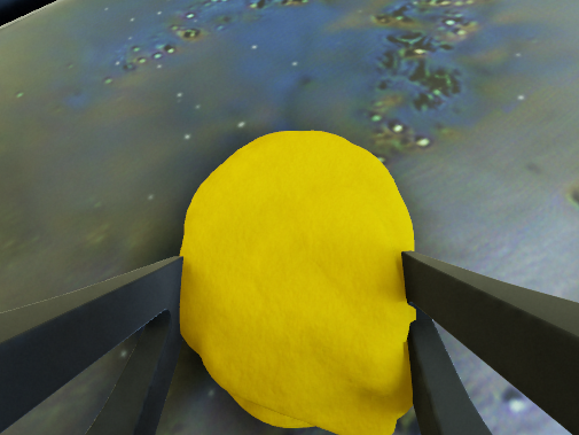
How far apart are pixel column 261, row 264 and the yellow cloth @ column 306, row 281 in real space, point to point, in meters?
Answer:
around 0.012 meters
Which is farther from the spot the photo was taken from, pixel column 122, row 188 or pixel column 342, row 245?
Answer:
pixel column 122, row 188
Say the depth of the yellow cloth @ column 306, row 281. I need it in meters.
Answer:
around 0.071 meters
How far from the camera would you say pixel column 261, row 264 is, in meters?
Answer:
around 0.074 meters
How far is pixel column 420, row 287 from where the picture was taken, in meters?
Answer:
around 0.062 meters
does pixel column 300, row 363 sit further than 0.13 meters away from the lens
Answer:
no
